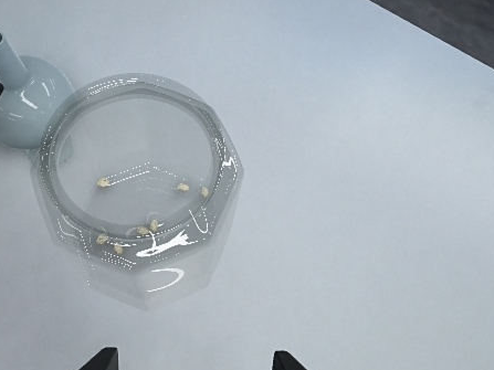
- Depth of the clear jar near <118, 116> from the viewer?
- 32.5 cm.
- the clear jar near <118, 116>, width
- 10.9 cm.
